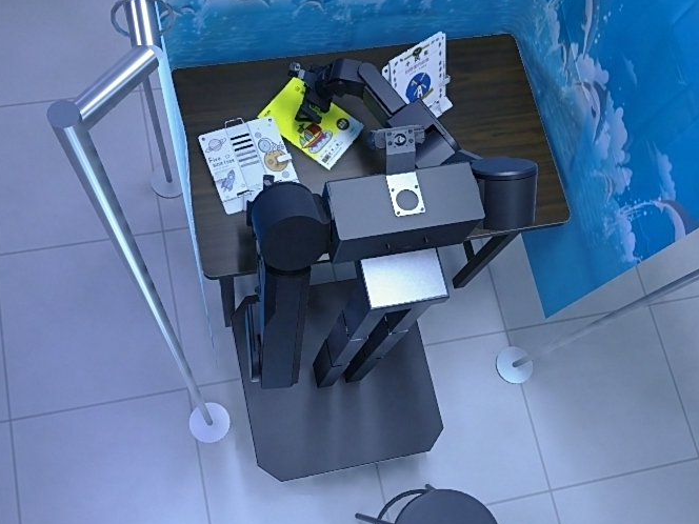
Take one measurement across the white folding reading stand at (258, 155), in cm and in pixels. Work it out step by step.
True size ≈ 21.0 cm
Opposite edges: (211, 175), (285, 145)
Size in the image = √((285 − 211)² + (175 − 145)²) = 80 px
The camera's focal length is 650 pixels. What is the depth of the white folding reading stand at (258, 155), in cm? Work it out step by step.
Depth = focal length × true size ÷ size in the image = 650 × 21.0 ÷ 80 = 170.6 cm
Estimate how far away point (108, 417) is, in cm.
222.2
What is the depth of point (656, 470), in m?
2.372
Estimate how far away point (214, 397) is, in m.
2.275
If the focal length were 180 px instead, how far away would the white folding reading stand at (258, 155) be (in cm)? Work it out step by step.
Depth = focal length × true size ÷ size in the image = 180 × 21.0 ÷ 80 = 47.2 cm
